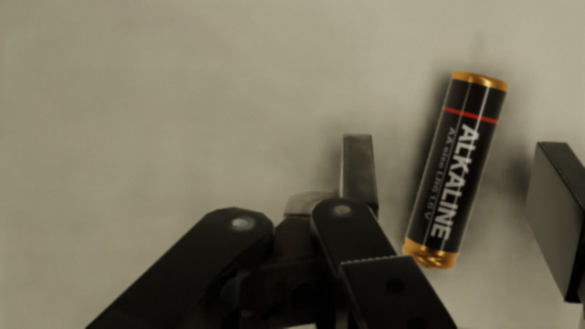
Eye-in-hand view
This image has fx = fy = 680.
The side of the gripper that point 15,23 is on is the left.
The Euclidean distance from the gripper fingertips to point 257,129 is 5.1 cm.
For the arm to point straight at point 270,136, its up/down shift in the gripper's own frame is 0.5 cm up.
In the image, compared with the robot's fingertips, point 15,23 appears higher.
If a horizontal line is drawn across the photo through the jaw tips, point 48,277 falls below it.
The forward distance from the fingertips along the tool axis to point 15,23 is 1.8 cm.
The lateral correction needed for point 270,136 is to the left.
